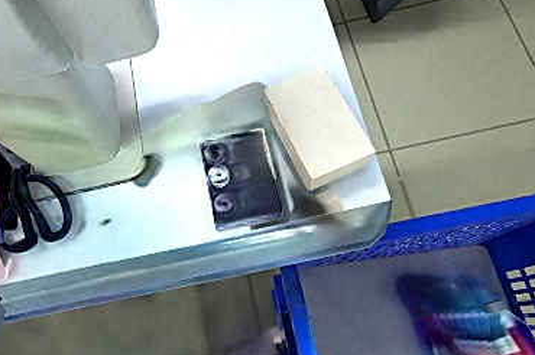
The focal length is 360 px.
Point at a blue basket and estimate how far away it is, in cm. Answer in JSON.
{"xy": [522, 234], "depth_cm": 59.0}
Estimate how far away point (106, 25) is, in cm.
25.7
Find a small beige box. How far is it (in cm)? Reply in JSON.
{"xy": [315, 150], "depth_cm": 34.2}
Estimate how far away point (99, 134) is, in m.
0.365
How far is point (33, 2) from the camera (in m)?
0.236
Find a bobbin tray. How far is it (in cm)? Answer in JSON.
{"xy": [263, 204], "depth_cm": 36.2}
